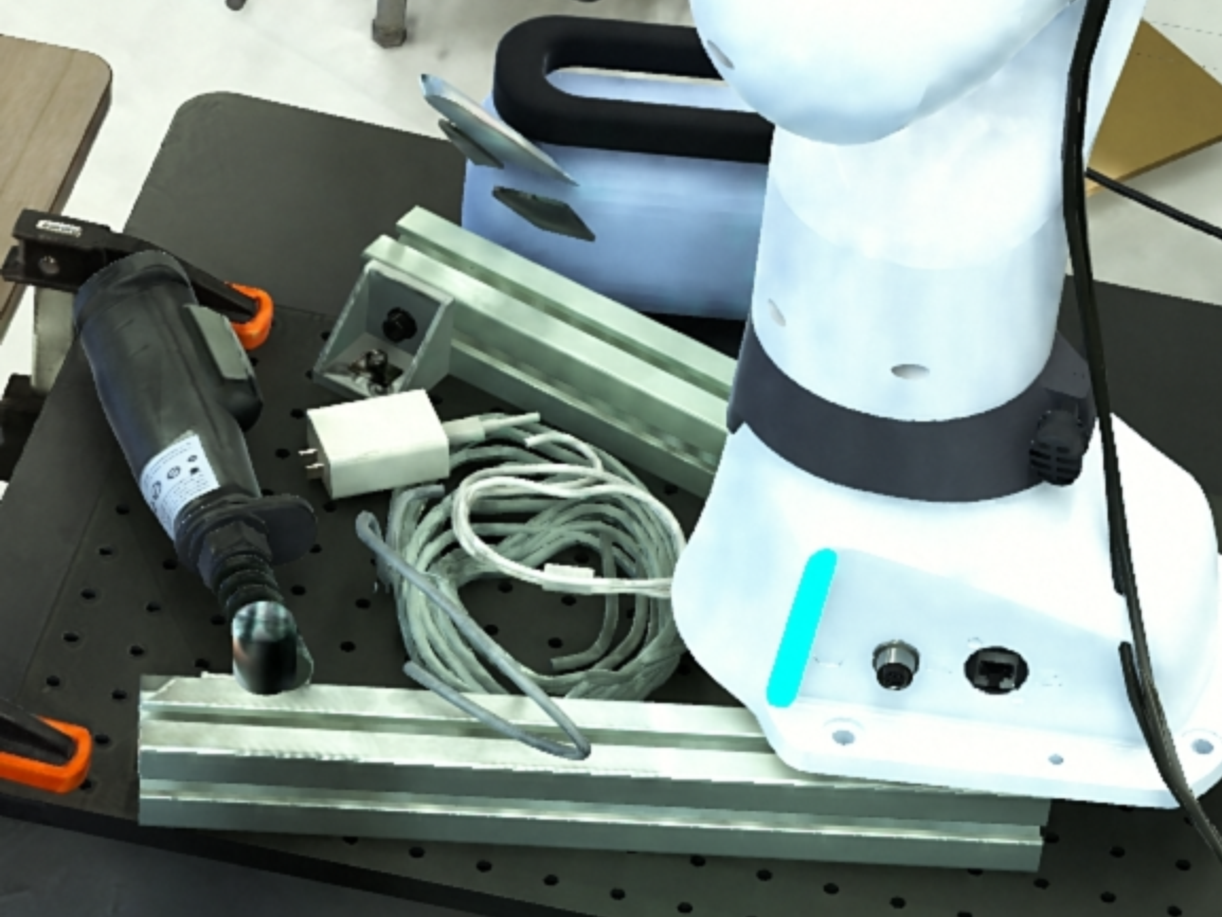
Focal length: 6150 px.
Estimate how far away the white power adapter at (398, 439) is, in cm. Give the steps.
Actual span ≈ 9.5 cm
Edge pixels: (301, 458), (537, 414)
Span in pixels = sqrt((537 - 301)^2 + (458 - 414)^2) = 240 px
Distance from the camera = focal length * actual span / span in pixels = 6150 * 9.5 / 240 = 243.4 cm
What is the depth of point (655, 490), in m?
2.426
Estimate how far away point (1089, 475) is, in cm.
223.5
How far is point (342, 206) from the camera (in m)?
2.558
